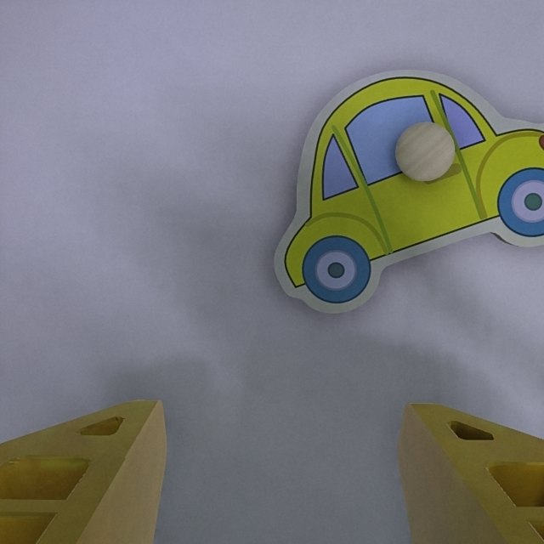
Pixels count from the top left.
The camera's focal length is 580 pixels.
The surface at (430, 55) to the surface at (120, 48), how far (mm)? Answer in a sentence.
The direct distance between the surface at (430, 55) and the surface at (120, 48) works out to 73 mm.
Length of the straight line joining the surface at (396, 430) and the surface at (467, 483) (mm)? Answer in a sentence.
The distance of the surface at (396, 430) from the surface at (467, 483) is about 75 mm.
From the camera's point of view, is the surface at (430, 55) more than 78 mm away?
yes
